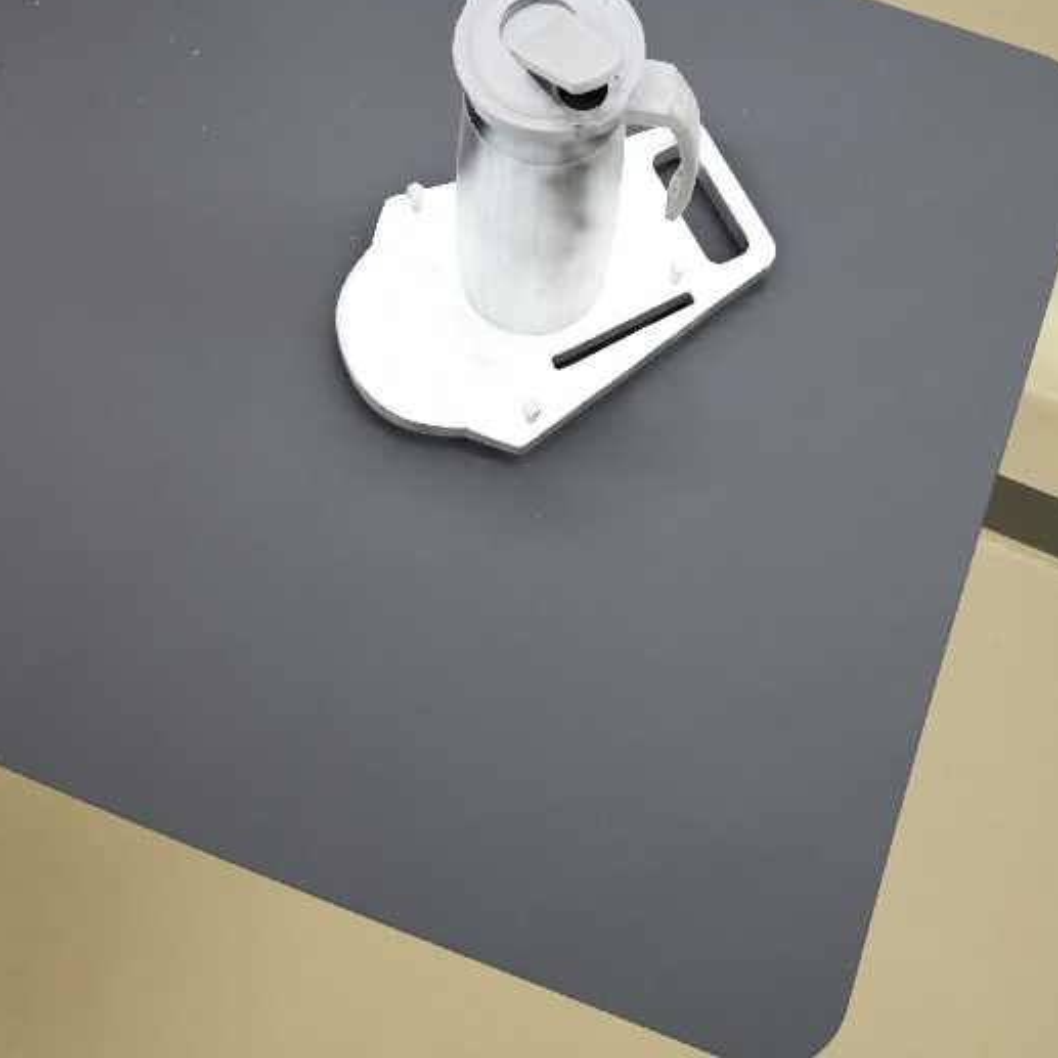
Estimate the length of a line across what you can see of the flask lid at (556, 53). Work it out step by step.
Real size ≈ 8.7 cm
Endpoints: (452, 53), (644, 53)
Size in the image = 644 - 452 = 192 px
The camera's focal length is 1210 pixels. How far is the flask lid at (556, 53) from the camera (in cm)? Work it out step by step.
Distance = focal length * real size / size in the image = 1210 * 8.7 / 192 = 54.8 cm
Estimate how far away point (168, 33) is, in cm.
84.5
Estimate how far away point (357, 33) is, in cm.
84.4
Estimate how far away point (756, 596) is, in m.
0.736
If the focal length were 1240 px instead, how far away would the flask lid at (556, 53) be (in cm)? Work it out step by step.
Distance = focal length * real size / size in the image = 1240 * 8.7 / 192 = 56.2 cm
